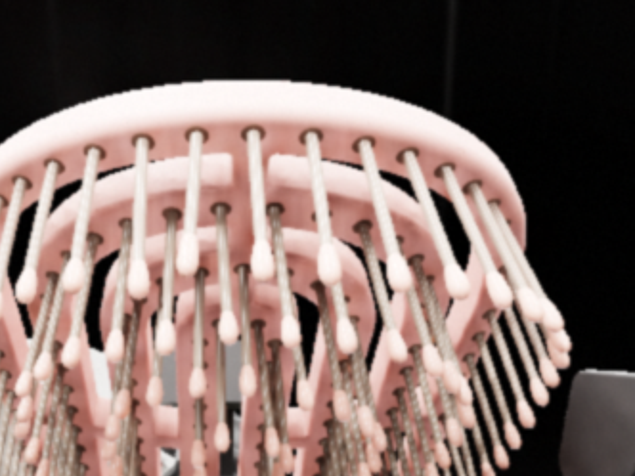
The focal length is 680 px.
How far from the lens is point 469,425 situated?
7.4 cm

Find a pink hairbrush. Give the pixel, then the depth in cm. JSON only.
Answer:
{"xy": [213, 245], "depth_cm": 7.3}

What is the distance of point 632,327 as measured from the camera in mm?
1246

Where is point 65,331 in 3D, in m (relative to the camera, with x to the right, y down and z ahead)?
(-0.033, 0.012, 0.084)

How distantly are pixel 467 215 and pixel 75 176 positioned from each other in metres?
0.036

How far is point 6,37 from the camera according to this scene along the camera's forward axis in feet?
3.832

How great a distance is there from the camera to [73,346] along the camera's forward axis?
2.25 inches

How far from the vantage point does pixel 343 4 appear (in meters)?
1.176

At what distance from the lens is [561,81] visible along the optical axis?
4.055 feet

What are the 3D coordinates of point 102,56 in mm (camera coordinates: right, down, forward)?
(-371, -308, 1152)

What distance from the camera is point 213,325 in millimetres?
82

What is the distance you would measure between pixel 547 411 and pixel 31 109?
1.084 m

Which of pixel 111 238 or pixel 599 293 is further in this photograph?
pixel 599 293

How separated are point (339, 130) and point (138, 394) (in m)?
0.052

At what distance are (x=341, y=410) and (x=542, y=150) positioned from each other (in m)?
1.239

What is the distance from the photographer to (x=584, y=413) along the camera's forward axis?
0.091 metres
